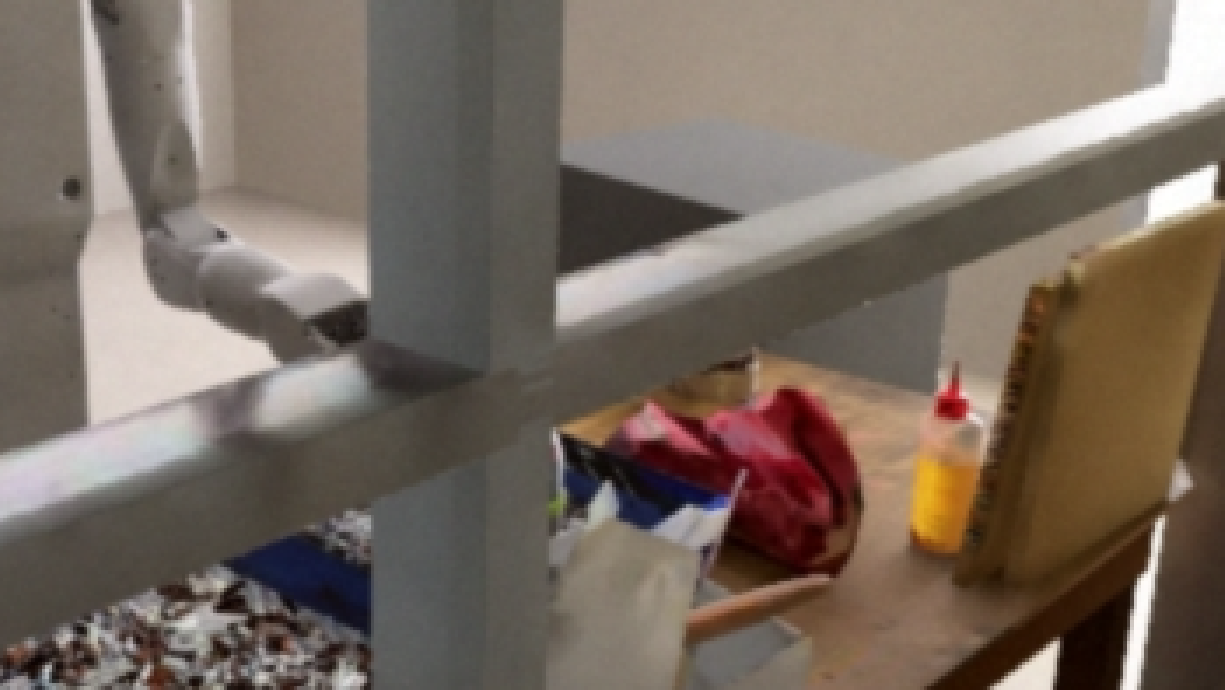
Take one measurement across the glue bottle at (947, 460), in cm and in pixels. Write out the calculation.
Physical size: about 13.7 cm
Opposite edges: (938, 552), (958, 368)
Apparent size = sqrt((958 - 938)^2 + (552 - 368)^2) = 185 px
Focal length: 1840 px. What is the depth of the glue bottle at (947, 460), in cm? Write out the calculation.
Distance = focal length * physical size / apparent size = 1840 * 13.7 / 185 = 136.3 cm
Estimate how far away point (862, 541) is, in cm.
136.6
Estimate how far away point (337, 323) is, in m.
2.098
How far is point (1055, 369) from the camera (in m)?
1.222
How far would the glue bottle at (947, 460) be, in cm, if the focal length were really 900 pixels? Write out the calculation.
Distance = focal length * physical size / apparent size = 900 * 13.7 / 185 = 66.6 cm
